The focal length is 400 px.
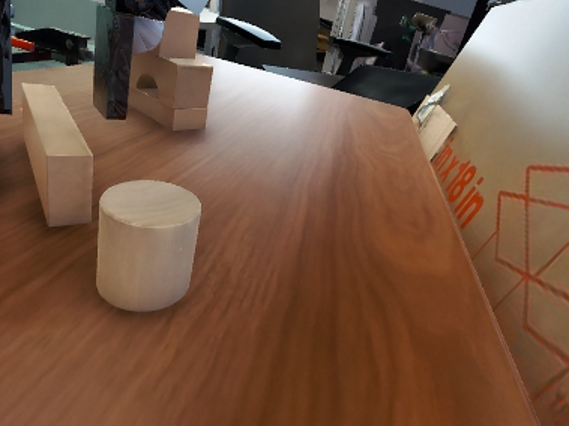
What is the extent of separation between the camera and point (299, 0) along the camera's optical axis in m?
1.41

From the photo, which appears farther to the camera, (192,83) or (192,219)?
(192,83)

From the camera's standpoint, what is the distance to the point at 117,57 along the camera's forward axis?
13.3 centimetres

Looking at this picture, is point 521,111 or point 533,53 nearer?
point 521,111

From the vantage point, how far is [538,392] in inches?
5.83

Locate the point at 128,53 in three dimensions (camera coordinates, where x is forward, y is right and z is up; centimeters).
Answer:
(13.5, -5.4, 5.6)

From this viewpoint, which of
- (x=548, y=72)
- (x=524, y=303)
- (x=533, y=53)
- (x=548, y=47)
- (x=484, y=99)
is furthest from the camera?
(x=484, y=99)

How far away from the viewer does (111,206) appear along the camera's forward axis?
0.11 m

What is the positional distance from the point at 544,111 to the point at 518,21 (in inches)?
8.26

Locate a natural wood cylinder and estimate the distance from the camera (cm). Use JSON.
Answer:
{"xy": [156, 228], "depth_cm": 10.6}

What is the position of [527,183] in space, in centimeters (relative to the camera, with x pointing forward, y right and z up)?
(22.3, 13.7, 1.7)

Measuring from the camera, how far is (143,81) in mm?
277

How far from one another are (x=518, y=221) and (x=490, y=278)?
0.03 m

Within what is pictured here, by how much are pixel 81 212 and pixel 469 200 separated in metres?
0.25

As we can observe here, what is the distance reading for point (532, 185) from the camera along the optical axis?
0.22 m

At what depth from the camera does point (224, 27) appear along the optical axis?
3.561 feet

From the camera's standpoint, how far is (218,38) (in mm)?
1246

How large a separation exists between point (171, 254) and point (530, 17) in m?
0.42

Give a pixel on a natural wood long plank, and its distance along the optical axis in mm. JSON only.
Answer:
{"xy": [66, 177], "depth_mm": 138}

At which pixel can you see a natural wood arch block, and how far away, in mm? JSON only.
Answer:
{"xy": [185, 89], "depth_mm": 253}
